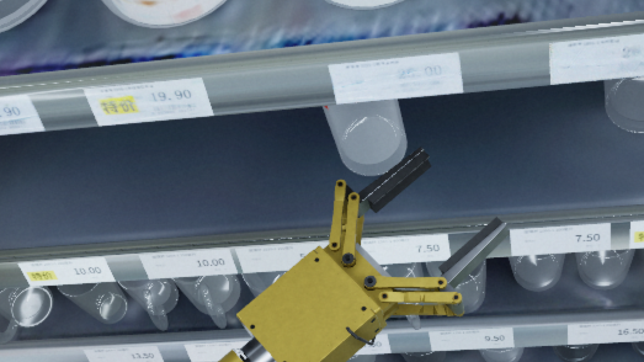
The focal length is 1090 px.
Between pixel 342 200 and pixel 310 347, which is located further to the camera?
pixel 342 200

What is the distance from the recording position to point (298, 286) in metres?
0.917

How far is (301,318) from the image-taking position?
0.902m

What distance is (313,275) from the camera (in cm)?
91.9

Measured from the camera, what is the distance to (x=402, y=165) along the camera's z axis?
96.4 cm

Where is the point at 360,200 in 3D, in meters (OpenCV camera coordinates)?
(0.034, 0.017, 0.955)

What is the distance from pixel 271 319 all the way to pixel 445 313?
0.147 m

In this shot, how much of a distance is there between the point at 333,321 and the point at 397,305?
60 mm

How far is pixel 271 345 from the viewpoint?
35.26 inches

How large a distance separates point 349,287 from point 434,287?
0.232 feet

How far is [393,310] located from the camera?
919 mm

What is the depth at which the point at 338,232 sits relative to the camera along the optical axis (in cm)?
93.9

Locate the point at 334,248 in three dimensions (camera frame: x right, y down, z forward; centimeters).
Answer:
(1.1, 5.8, 93.3)

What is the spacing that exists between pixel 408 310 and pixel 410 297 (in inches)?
1.09

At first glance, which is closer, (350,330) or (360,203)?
(350,330)

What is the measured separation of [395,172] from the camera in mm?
962

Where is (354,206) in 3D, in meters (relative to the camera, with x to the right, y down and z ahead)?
(0.028, 0.022, 0.948)

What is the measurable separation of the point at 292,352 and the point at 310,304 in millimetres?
44

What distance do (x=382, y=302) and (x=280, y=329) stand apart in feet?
0.289

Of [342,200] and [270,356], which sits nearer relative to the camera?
[270,356]

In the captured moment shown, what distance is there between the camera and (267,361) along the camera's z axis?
0.891m
